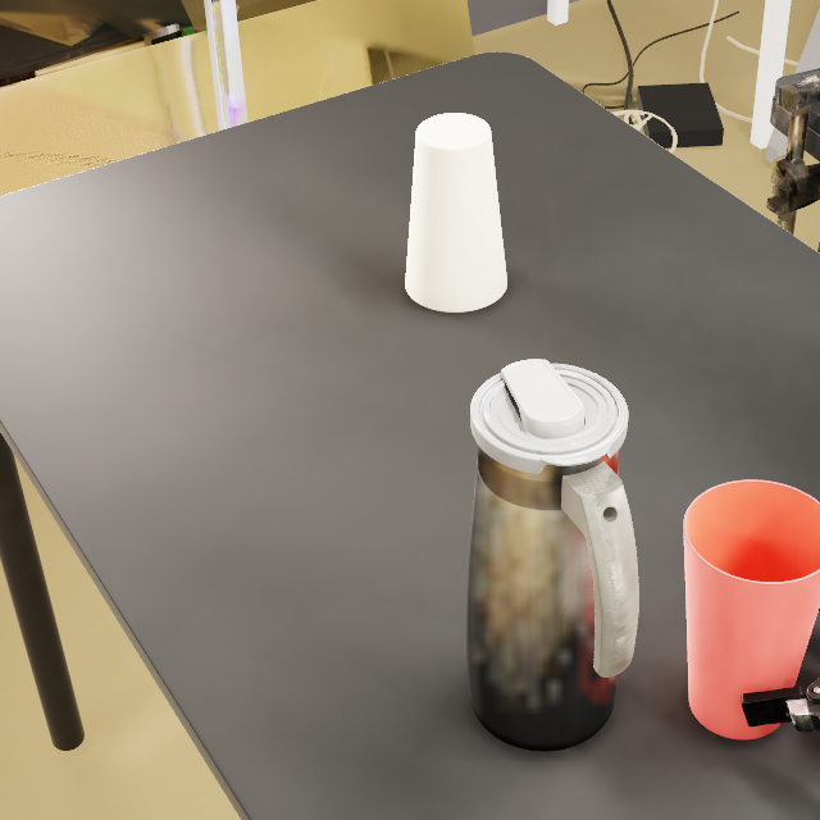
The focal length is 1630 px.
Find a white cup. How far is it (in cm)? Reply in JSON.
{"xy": [454, 159], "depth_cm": 128.9}
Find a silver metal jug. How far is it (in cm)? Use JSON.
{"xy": [563, 565], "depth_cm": 90.2}
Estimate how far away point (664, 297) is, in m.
1.37
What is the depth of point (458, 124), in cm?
131.5
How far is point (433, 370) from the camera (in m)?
1.30
